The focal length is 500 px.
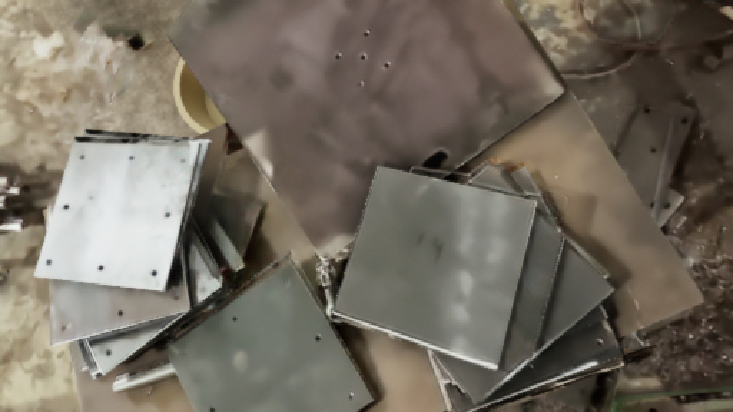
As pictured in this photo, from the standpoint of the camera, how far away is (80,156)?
43.5 centimetres

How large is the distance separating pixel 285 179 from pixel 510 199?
0.177 m

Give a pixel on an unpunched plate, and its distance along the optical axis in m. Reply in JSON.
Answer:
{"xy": [573, 281], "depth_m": 0.349}

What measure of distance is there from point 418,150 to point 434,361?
16.3 centimetres

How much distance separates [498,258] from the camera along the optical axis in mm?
360

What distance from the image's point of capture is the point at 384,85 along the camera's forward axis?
405mm

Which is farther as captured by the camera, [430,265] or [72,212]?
[72,212]

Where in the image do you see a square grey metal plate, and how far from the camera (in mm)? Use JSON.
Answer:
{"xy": [400, 272], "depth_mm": 371}

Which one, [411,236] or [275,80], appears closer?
[411,236]

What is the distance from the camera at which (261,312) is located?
39.2cm

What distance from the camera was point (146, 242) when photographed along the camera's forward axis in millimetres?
399

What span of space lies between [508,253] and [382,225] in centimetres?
9.5

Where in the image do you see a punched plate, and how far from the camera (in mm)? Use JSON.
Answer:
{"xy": [130, 198], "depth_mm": 413}

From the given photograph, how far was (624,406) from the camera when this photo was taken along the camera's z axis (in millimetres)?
763

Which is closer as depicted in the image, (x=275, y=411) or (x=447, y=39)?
(x=275, y=411)

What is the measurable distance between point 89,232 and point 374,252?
0.779 ft

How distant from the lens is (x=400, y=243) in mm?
377

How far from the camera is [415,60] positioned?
40.4cm

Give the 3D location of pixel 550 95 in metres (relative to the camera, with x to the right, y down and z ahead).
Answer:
(0.149, -0.090, 0.403)

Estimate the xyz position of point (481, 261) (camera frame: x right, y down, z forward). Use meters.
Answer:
(0.084, 0.040, 0.362)
